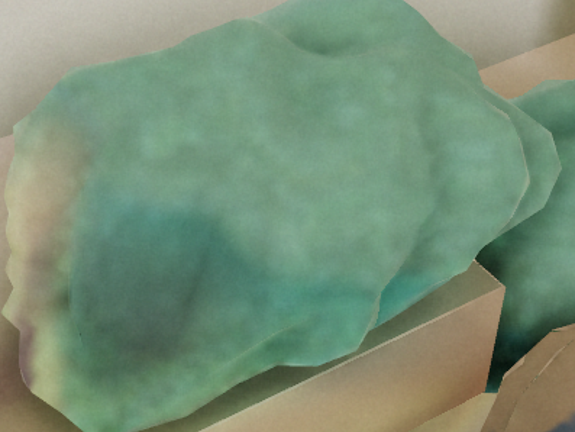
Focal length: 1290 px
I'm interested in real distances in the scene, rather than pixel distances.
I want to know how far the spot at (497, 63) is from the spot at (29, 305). ~27.9cm
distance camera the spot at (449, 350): The depth is 37.3cm.
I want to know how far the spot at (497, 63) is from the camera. That's 54.3cm.
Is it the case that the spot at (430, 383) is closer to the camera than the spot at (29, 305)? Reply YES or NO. NO.
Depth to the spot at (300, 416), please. The depth is 34.8cm.
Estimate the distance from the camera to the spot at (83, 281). Maybe 30.4cm.
